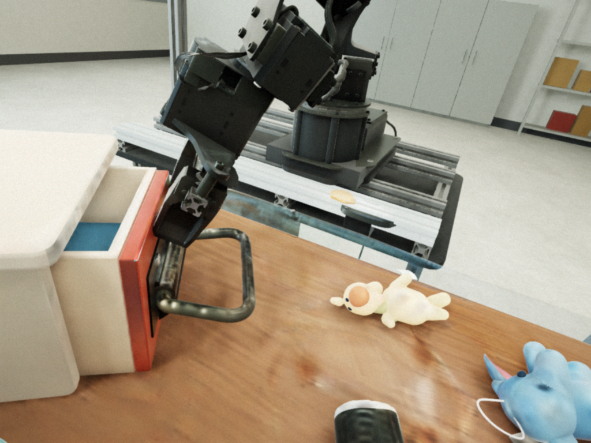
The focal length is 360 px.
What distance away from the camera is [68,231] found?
6.44 inches

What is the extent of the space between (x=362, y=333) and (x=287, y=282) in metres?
0.074

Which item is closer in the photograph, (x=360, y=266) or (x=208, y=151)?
(x=208, y=151)

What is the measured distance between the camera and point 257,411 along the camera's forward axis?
0.659ft

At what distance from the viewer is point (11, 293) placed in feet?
0.506

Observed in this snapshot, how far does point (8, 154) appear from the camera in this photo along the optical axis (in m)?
0.213

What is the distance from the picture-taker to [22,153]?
0.217 m

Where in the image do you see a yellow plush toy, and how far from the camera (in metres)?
[412,301], 0.264 metres

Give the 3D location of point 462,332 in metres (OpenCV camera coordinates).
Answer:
(0.129, 0.086, 0.275)

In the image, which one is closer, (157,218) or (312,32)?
(312,32)

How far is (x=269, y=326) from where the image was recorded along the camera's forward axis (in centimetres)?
25.5

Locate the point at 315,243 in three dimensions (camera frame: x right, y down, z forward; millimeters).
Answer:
(21, 22, 359)

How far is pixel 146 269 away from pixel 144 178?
7.9cm

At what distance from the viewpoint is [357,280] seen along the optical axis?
1.031 feet

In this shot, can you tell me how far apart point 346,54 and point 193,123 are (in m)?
0.285

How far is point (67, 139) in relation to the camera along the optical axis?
0.803 ft

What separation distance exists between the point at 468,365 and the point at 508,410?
43 mm
